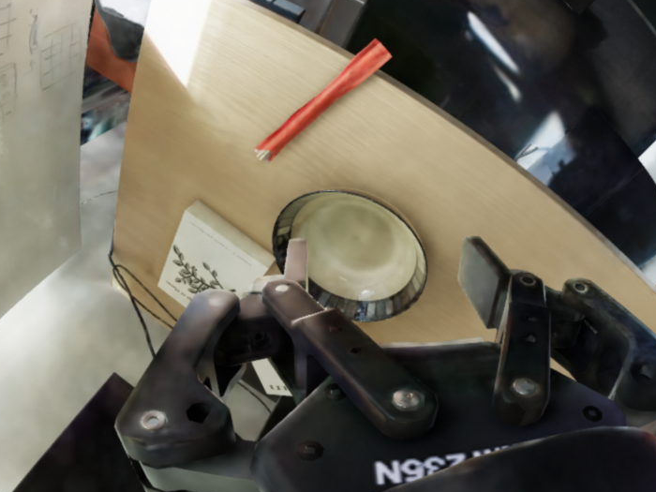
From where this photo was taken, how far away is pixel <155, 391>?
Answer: 0.078 meters
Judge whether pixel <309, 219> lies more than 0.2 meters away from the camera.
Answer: yes
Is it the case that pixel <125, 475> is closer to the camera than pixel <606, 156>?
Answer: yes
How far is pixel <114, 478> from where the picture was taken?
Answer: 0.507 meters
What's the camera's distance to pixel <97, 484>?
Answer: 0.488 meters
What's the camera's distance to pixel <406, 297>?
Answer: 0.516 meters
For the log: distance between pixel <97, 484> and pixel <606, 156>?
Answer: 1.218 meters
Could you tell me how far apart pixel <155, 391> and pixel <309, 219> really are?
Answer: 0.462 meters
